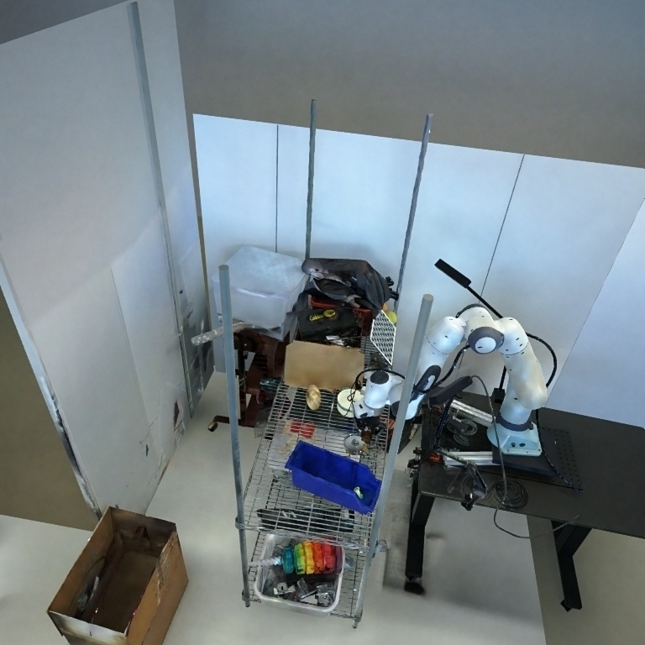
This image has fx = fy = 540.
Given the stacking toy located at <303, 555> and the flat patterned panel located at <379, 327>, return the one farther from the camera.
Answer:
The flat patterned panel
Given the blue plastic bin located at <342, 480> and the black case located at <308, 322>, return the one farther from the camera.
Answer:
The black case
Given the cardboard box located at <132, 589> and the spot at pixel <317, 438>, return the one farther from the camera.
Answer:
The spot at pixel <317, 438>
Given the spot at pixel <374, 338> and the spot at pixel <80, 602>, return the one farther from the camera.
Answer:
The spot at pixel <374, 338>
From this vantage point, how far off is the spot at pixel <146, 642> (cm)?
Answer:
About 212cm
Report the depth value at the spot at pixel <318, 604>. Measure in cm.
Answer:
About 229cm
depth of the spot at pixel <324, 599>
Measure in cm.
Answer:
About 223cm
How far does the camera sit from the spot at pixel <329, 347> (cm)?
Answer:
About 248cm
